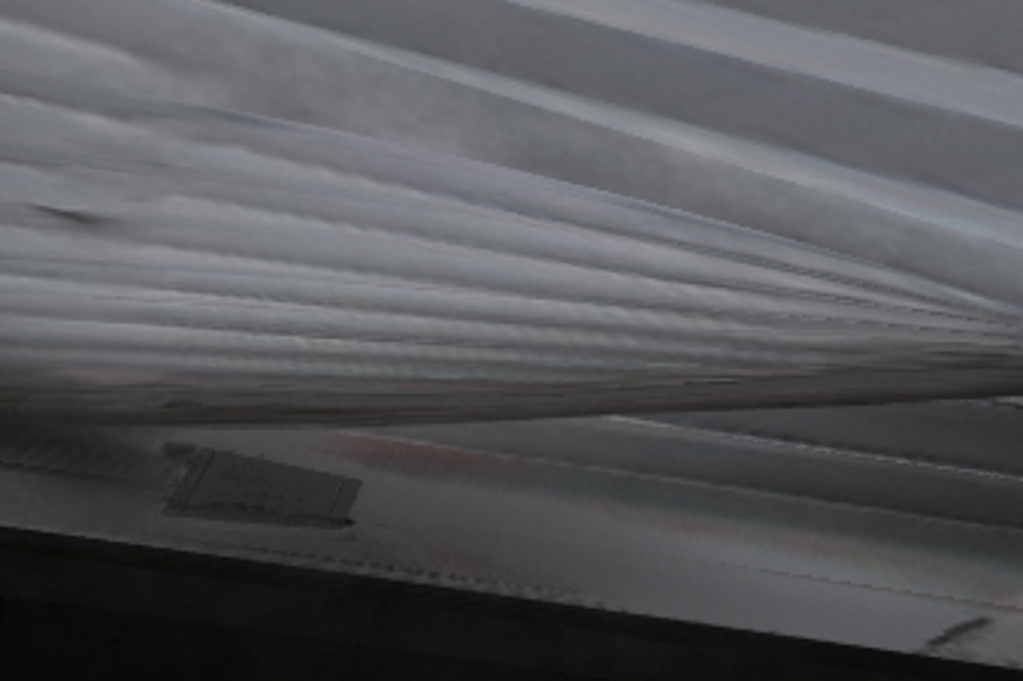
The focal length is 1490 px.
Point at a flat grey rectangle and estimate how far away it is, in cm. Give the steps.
Pixel: (252, 497)
Edges: (178, 481), (356, 496)
Apparent size = sqrt((356 - 178)^2 + (496 - 481)^2) = 179 px
Real size: about 8.1 cm
Depth = focal length * real size / apparent size = 1490 * 8.1 / 179 = 67.4 cm
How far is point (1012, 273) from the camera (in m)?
0.606
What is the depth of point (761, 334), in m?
0.629
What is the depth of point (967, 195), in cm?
56.9
